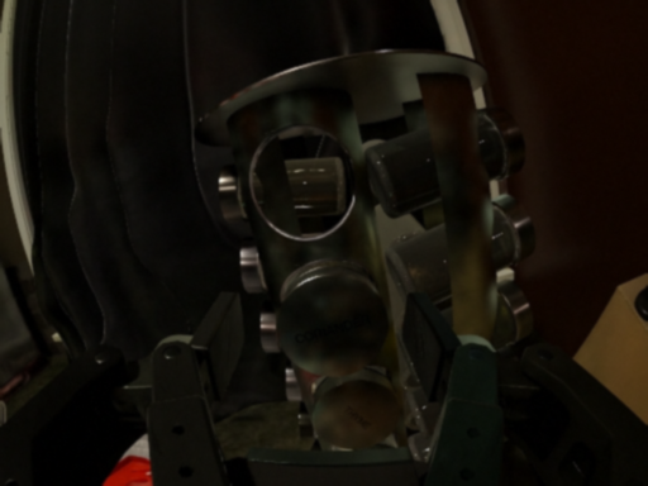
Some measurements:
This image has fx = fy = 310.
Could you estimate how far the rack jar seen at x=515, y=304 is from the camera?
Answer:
about 16.7 cm
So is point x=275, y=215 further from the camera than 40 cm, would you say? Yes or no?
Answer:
no
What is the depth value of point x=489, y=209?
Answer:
about 14.6 cm
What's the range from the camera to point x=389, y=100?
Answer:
about 17.2 cm
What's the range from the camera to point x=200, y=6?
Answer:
about 35.7 cm
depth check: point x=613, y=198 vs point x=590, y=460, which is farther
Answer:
point x=613, y=198
